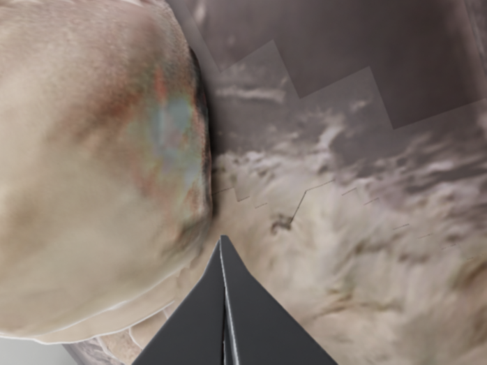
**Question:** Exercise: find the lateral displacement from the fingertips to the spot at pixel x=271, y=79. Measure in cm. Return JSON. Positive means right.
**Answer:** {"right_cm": 2.6}

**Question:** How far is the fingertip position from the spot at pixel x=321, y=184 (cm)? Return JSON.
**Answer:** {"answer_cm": 6.6}

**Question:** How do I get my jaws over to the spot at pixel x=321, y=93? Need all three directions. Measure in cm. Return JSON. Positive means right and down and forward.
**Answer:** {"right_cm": 4.9, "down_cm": -6.4, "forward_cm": 3.7}

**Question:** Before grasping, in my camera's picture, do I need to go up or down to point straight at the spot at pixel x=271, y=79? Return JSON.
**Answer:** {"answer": "up"}

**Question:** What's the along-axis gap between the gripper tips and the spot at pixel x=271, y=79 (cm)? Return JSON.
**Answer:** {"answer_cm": 4.6}

